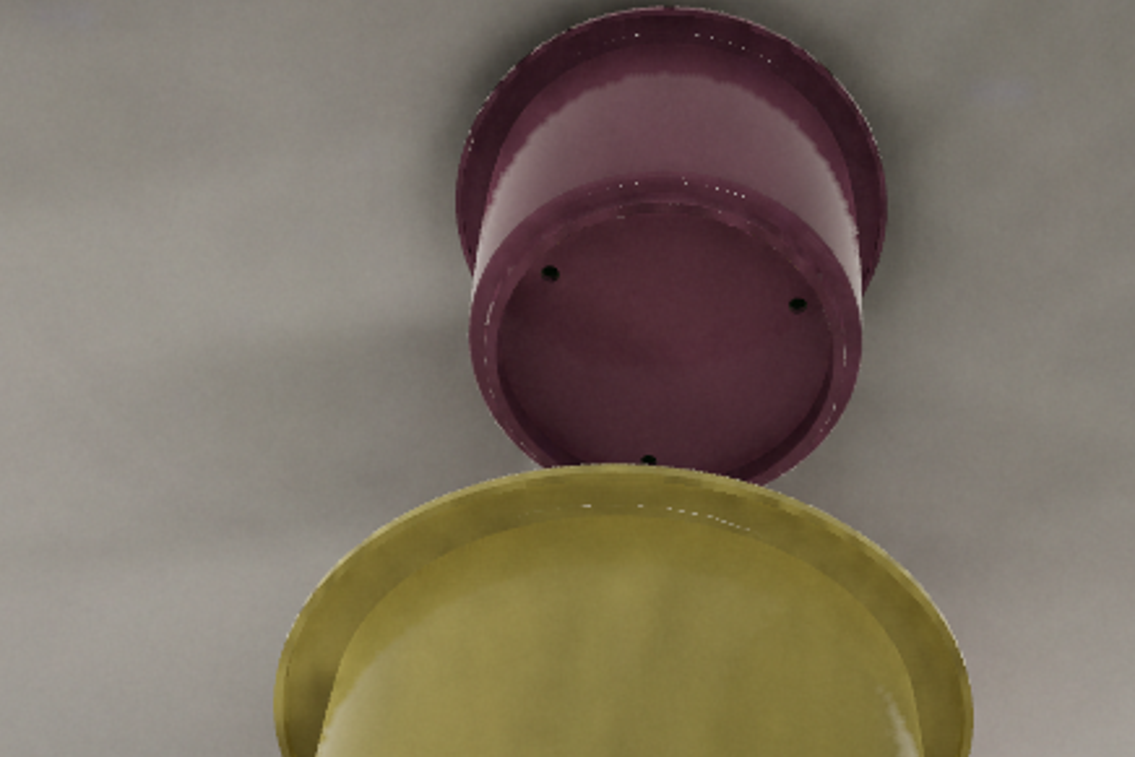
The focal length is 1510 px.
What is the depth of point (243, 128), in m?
0.211
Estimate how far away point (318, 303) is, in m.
0.229
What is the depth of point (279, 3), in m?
0.200
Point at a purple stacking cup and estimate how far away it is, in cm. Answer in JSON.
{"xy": [745, 172], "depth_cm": 17.0}
